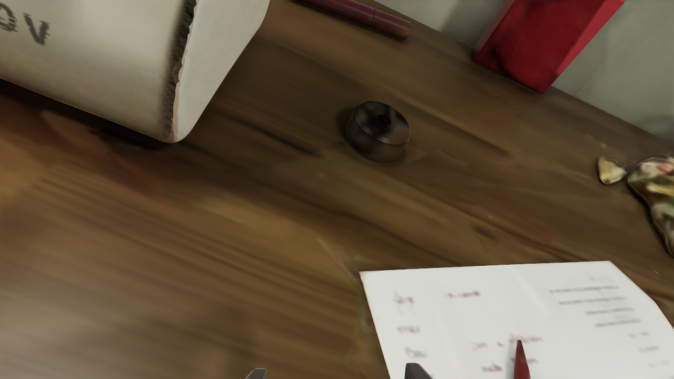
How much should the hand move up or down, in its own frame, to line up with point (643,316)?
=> down 4 in
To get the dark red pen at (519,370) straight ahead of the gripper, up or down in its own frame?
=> down
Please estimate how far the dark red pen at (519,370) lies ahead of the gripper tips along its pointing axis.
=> 3 in
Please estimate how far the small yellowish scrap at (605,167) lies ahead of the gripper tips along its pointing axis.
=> 11 in
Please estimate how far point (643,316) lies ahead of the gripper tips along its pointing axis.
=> 6 in
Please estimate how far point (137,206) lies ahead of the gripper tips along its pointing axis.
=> 4 in
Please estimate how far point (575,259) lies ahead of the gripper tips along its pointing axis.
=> 7 in
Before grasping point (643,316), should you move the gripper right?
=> yes
